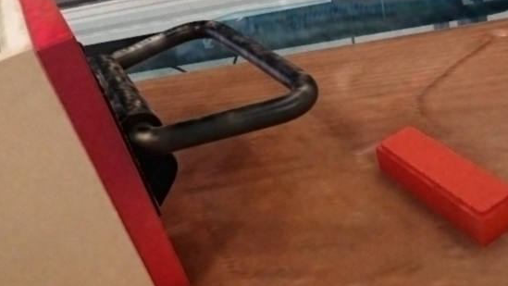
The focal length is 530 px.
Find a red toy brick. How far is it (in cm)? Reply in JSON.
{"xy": [479, 193], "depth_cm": 15.0}
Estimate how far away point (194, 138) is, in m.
0.155
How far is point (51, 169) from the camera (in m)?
0.127
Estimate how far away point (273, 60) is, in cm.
19.0
